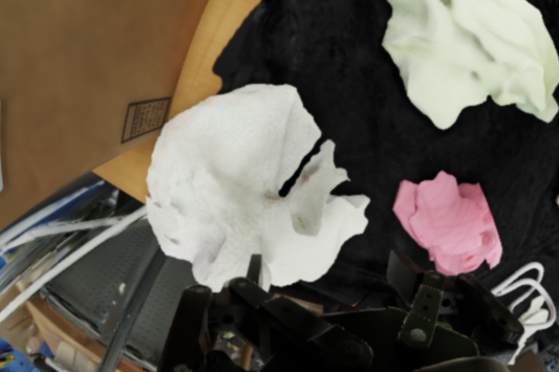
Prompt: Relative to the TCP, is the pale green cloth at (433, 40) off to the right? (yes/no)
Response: yes

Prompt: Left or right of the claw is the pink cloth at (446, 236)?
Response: Measured against the claw, the pink cloth at (446, 236) lies right.

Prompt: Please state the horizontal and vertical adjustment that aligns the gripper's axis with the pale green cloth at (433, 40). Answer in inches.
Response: To line the gripper up with the pale green cloth at (433, 40) in its own frame, it should move 4.0 in right and 7.1 in up.

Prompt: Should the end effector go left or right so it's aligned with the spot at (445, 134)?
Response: To reach the spot at (445, 134), the hand has to go right.

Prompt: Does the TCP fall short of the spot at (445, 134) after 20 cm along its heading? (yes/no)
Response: no

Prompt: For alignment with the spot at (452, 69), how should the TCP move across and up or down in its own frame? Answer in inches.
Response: To center the spot at (452, 69) on the tool axis, the gripper moves 5.4 in right and 6.4 in up.

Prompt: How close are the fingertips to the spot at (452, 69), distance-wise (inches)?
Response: The gap from the gripper tips to the spot at (452, 69) is around 8.6 in.

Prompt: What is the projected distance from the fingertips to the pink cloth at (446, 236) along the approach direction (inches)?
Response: The along-axis distance from the fingertips to the pink cloth at (446, 236) works out to 3.9 in.

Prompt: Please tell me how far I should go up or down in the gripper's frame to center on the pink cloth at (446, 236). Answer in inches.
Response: In the end effector's frame, the vertical correction needed to align with the pink cloth at (446, 236) is 1.0 in down.

